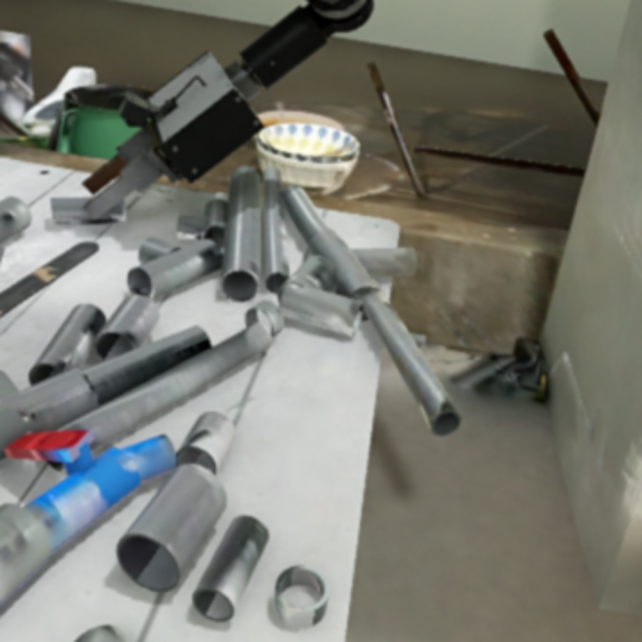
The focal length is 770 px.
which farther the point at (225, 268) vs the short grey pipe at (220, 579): The point at (225, 268).
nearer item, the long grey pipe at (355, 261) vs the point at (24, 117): The long grey pipe at (355, 261).
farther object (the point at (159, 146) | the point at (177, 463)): The point at (159, 146).
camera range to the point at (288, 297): 60.5 centimetres.
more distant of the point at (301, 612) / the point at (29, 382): The point at (29, 382).
